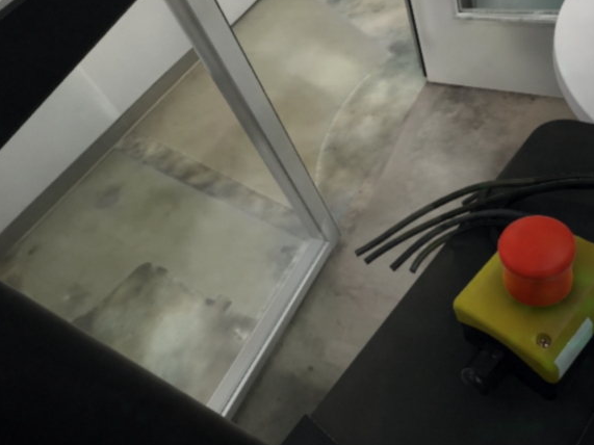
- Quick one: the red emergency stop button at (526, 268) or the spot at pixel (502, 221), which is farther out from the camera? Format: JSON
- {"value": "spot at pixel (502, 221)"}
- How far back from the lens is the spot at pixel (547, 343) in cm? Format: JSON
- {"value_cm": 23}
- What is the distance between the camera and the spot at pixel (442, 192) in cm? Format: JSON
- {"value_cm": 151}
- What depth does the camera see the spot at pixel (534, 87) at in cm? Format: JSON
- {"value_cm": 159}
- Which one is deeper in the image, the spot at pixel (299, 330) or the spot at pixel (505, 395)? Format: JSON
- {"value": "spot at pixel (299, 330)"}
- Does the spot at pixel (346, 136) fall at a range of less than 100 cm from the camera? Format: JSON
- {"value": false}
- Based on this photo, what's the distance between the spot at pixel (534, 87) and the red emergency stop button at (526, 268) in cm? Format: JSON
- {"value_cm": 166}
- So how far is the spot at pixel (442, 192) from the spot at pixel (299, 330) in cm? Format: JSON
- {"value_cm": 67}
